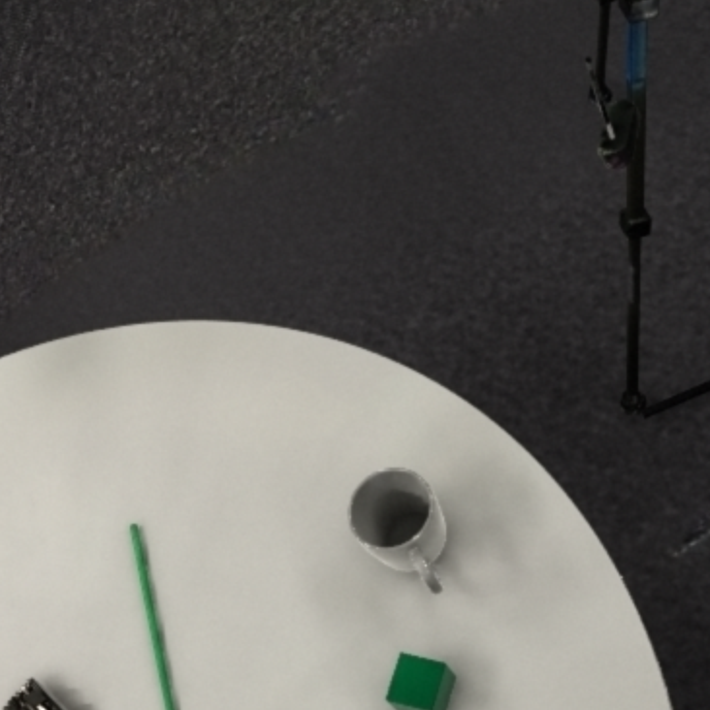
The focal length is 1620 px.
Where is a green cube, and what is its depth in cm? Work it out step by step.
Location: (419, 679)
Opposite edges: (391, 679), (451, 694)
Size in pixels = √((451 − 391)² + (694 − 679)²) = 62 px
Actual size ≈ 6.3 cm
Distance from the camera = focal length × actual size / size in pixels = 1620 × 6.3 / 62 = 164.6 cm
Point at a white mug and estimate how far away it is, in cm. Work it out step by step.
Location: (396, 532)
Opposite edges: (355, 488), (443, 546)
Size in pixels = √((443 − 355)² + (546 − 488)²) = 105 px
Actual size ≈ 10.8 cm
Distance from the camera = focal length × actual size / size in pixels = 1620 × 10.8 / 105 = 166.6 cm
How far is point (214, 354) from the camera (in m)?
1.85
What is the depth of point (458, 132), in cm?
283.1
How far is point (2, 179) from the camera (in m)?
2.97
